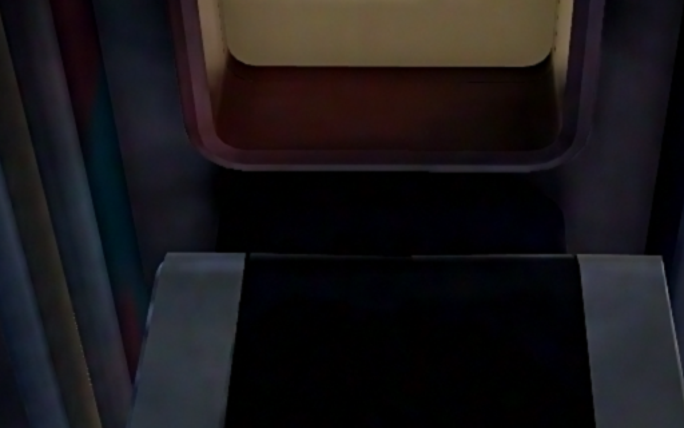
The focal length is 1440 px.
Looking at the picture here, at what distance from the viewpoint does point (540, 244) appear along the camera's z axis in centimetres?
10.7

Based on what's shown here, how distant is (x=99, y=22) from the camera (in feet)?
0.333

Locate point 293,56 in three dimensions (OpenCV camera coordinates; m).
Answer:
(-0.004, -0.012, 0.106)

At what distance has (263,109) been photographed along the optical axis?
102mm

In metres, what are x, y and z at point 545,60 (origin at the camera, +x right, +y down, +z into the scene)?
(0.015, -0.011, 0.104)

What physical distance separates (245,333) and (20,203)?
3.2 cm

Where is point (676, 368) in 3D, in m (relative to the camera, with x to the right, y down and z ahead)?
(0.018, 0.008, 0.075)

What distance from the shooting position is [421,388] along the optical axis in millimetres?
75

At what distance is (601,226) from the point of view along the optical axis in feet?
0.372

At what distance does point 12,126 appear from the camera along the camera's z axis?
0.102 m

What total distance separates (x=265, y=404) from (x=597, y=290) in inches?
0.77

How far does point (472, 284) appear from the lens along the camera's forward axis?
3.15 inches

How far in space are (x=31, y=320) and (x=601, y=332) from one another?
0.050 meters

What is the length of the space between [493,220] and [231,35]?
2.4 cm

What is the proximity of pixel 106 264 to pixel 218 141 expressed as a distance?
0.014 metres

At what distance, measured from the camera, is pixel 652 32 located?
0.100 metres

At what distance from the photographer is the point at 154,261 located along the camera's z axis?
0.118 m
